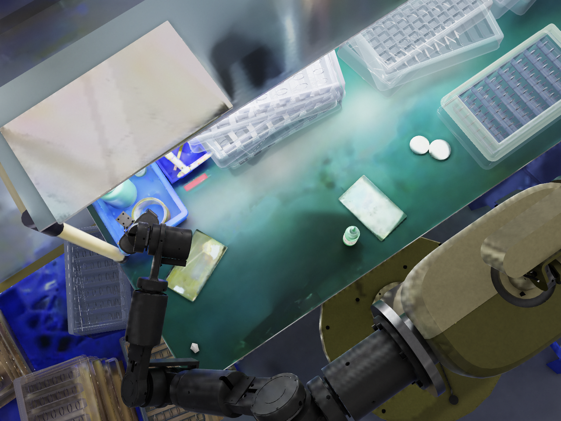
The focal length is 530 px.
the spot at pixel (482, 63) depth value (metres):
1.45
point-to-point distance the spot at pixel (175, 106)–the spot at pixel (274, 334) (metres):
0.63
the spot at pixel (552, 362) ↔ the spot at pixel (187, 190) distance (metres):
1.46
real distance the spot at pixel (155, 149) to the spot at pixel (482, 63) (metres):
0.98
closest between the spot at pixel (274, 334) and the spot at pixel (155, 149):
spot at pixel (155, 149)
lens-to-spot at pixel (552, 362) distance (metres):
1.92
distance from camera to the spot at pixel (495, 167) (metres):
1.38
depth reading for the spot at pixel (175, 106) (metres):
0.94
